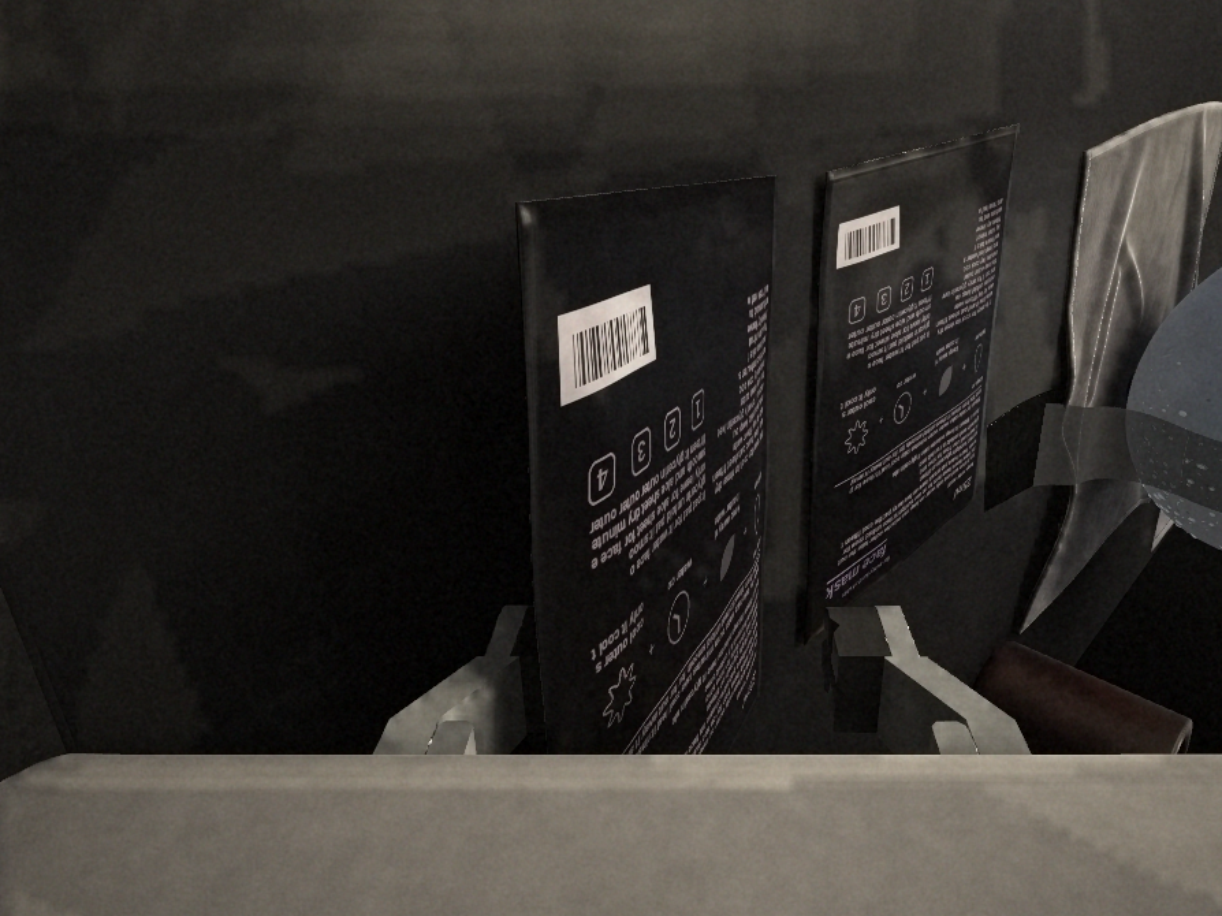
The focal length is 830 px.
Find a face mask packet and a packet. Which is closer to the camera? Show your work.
Face mask packet: pixel (890, 298), depth ≈ 29.1 cm
Packet: pixel (686, 553), depth ≈ 19.3 cm
Compare the depths: 19.3 < 29.1
Closer: packet
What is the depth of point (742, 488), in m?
0.232
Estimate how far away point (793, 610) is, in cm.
30.6
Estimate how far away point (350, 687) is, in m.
0.172
